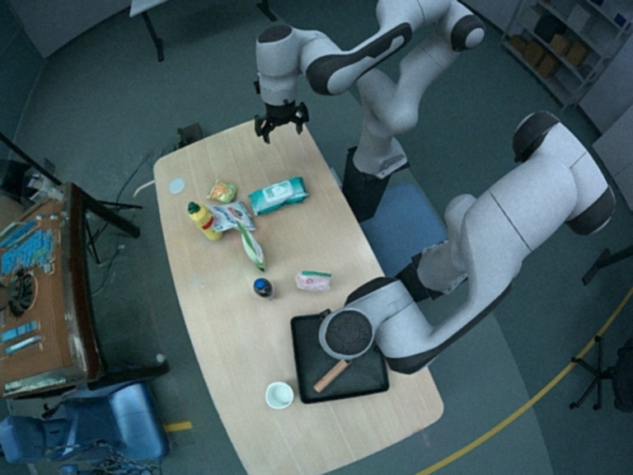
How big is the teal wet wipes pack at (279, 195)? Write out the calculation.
Real size ≈ 20.3 cm
Edge pixels: (251, 205), (304, 187)
Size in the image = √((304 - 251)² + (205 - 187)²) = 56 px
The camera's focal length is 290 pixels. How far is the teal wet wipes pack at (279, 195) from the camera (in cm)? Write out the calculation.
Depth = focal length · real size / size in the image = 290 · 20.3 / 56 = 105.1 cm
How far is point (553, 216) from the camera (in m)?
0.27
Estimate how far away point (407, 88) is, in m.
0.70
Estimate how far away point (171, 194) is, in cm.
106.8
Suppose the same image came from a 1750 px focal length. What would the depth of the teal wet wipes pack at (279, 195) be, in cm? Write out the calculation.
Depth = focal length · real size / size in the image = 1750 · 20.3 / 56 = 634.4 cm
